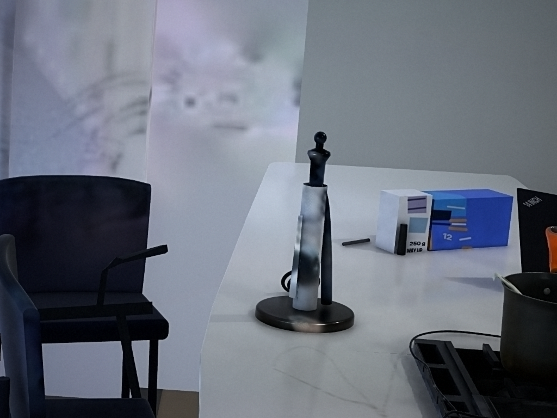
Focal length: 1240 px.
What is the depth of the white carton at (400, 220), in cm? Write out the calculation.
True span ~ 11.3 cm
Endpoints: (378, 218), (429, 223)
Span in the image = sqrt((429 - 378)**2 + (223 - 218)**2) = 51 px
Distance from the camera = focal length * true span / span in the image = 1240 * 11.3 / 51 = 274.7 cm
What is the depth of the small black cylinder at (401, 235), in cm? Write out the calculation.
True span ~ 6.9 cm
Endpoints: (400, 255), (403, 223)
Span in the image = sqrt((403 - 400)**2 + (255 - 223)**2) = 32 px
Distance from the camera = focal length * true span / span in the image = 1240 * 6.9 / 32 = 267.4 cm
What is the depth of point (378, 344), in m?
2.035
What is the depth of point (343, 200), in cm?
325.6
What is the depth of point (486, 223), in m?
2.815
